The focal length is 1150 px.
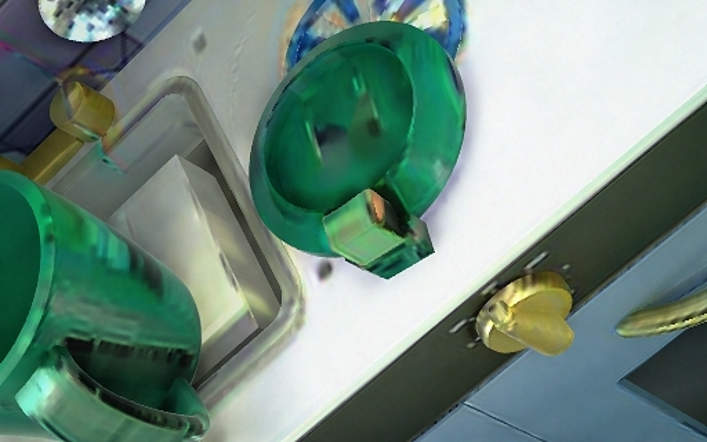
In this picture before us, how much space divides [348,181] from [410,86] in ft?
0.149

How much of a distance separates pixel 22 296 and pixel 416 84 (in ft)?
0.657

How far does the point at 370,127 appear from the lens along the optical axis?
464mm

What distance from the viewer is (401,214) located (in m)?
0.438

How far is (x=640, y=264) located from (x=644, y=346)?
2.74 inches

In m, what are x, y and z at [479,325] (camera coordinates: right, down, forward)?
(0.048, 0.040, 0.442)

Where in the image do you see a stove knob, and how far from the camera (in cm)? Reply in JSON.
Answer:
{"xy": [546, 304], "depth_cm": 44.2}

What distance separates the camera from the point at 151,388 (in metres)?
0.463

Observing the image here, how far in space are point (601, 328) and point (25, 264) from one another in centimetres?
25.0

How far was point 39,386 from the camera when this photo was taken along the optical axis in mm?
408

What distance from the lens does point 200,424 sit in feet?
1.444

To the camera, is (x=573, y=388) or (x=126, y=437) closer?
(x=126, y=437)

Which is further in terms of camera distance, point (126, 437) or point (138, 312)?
point (138, 312)

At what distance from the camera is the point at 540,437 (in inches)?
21.47

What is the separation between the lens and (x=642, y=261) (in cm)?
46.6

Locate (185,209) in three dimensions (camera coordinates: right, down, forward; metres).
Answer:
(-0.077, -0.005, 0.529)

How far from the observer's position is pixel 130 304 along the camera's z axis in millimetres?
445
